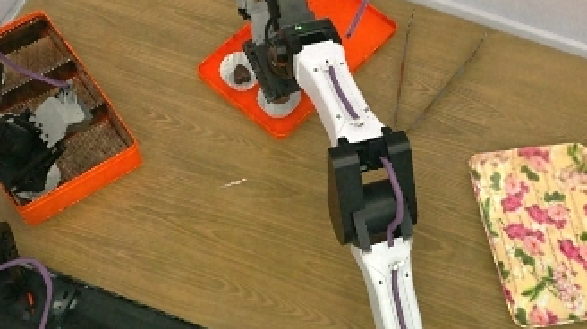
Can you tell how far the orange box at (34, 217) is from the camera? (Unit: millimetres)
1086 mm
Could you tell me how far apart the orange box at (34, 217) and the pink flower patterned tray at (561, 197) really are? (Unit: millimetres)
827 mm
What's the distance from my viewpoint to pixel (237, 258)? (Unit: millimetres)
1089 mm
What depth would a depth sensor at the camera report for the pink flower patterned tray at (561, 197)? (Unit: millimetres)
1149 mm
How far back from the lens is pixel (550, 170)? (Unit: millimetres)
1172 mm
distance from camera to pixel (342, 15)? (Unit: millimetres)
1317 mm
Tell me the distance from the viewpoint to pixel (151, 43). (Unit: millimetres)
1272 mm
